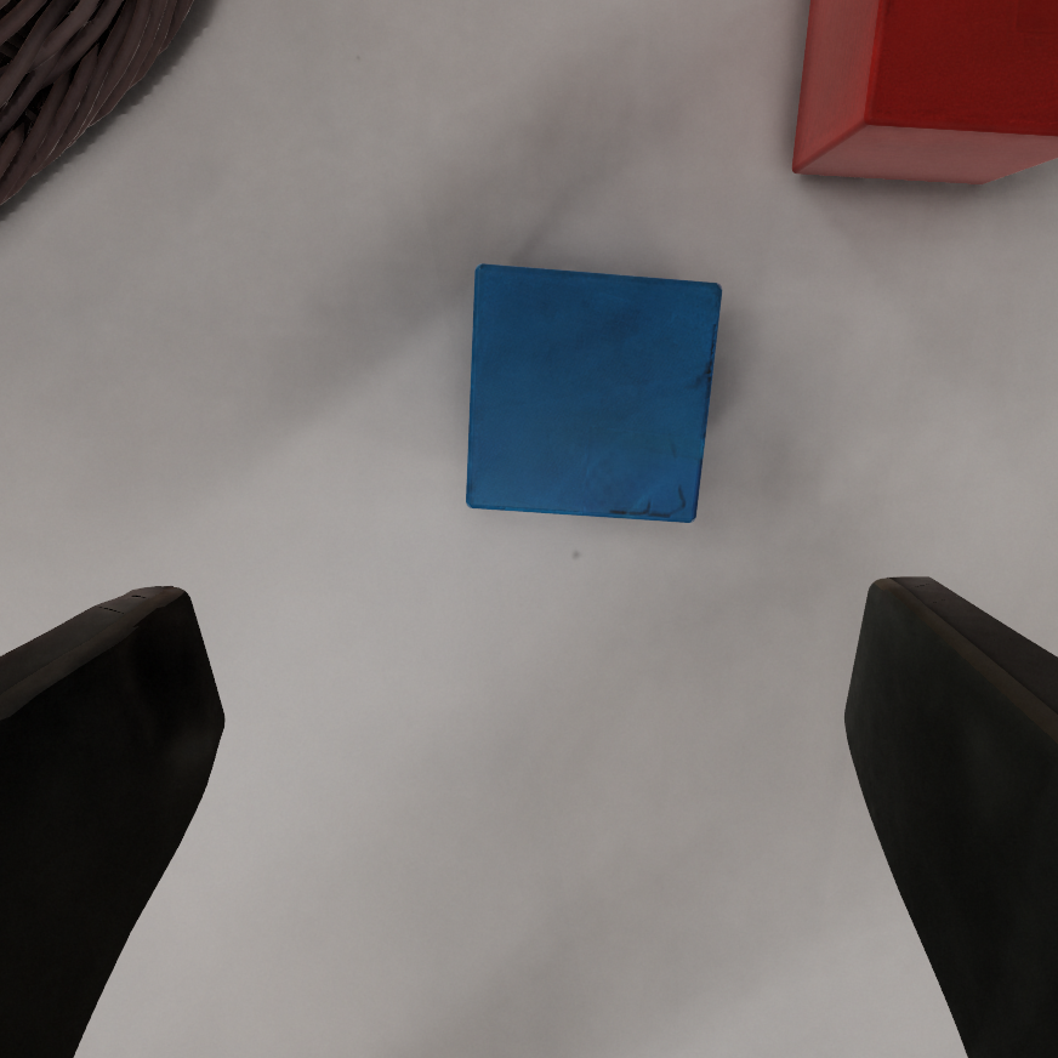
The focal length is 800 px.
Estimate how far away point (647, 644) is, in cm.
23.2
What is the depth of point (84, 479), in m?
0.215
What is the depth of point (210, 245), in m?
0.201
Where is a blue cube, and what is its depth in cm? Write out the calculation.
Position in the image: (596, 426)
Endpoints: (580, 515), (599, 273)
Size in pixels = √((599 - 580)² + (515 - 273)²) = 243 px
Real size ≈ 4.9 cm
Distance from the camera = focal length · real size / size in pixels = 800 · 4.9 / 243 = 16.1 cm
